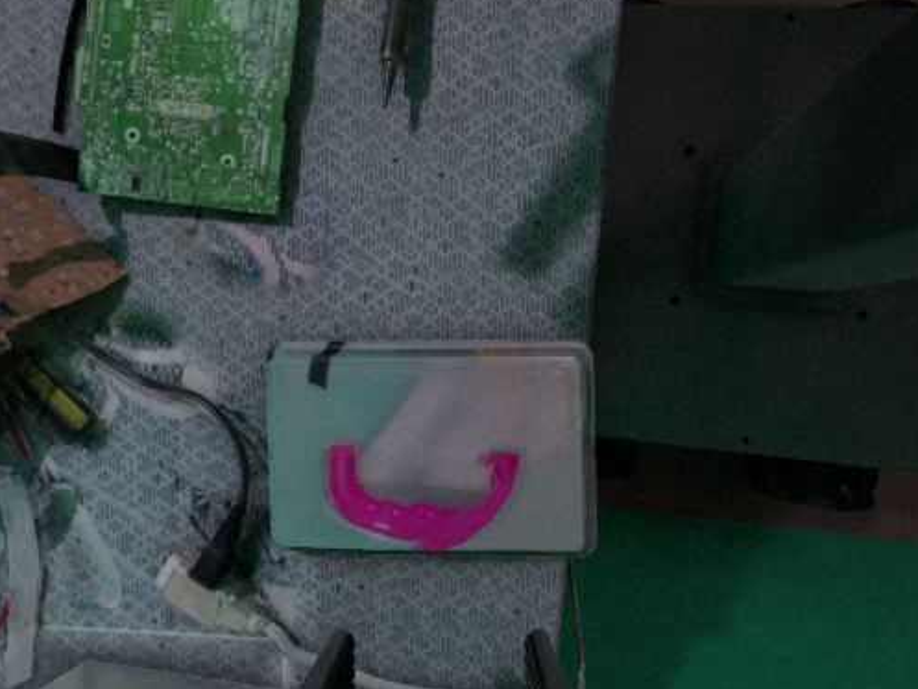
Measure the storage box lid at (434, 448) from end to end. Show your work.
Real size ≈ 16.7 cm
Opposite edges: (267, 448), (594, 448)
Apparent size = 594 − 267 = 327 px
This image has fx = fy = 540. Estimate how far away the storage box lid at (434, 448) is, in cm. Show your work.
Distance = focal length × real size ÷ apparent size = 540 × 16.7 ÷ 327 = 27.6 cm
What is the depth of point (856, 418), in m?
0.66
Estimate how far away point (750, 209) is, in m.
0.56
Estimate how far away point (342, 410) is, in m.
0.28
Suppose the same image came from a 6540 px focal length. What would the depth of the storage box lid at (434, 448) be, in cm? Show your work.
Distance = focal length × real size ÷ apparent size = 6540 × 16.7 ÷ 327 = 334.0 cm
